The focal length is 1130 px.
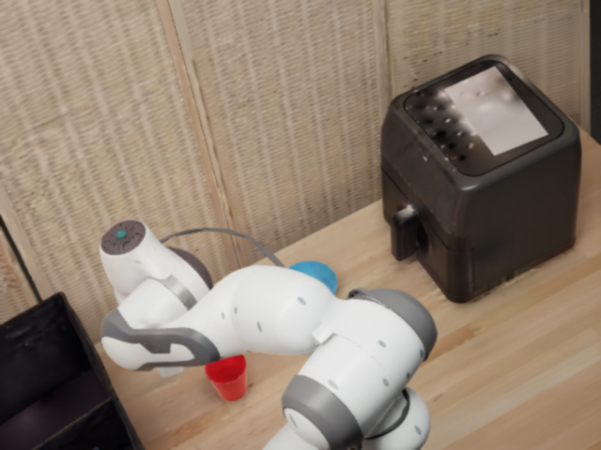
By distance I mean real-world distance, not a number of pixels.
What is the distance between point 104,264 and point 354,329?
472 millimetres

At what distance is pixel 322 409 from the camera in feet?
4.194

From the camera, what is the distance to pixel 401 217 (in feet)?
7.063

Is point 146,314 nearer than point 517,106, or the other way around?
point 146,314

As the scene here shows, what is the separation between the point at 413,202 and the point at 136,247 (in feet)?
2.309

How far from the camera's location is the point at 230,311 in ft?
4.609

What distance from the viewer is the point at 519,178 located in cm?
199.9

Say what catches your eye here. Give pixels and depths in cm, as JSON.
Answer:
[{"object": "pale grey rectangle", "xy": [496, 97], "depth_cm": 209.0}]

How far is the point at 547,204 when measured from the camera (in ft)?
6.851

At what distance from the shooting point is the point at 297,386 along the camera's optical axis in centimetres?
130.3

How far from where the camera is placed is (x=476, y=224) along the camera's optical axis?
202.4cm

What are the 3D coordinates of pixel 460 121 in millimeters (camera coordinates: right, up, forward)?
(292, 189, 2066)

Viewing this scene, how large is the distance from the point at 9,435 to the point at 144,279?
66.4 centimetres

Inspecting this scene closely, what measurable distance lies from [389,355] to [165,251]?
44.8 centimetres

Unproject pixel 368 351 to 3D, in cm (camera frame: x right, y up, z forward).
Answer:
(7.9, -14.6, 130.9)

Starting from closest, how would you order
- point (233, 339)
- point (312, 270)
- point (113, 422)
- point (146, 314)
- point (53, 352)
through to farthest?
1. point (233, 339)
2. point (146, 314)
3. point (113, 422)
4. point (53, 352)
5. point (312, 270)

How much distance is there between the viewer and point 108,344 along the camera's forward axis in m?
1.583

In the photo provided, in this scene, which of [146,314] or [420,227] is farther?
[420,227]
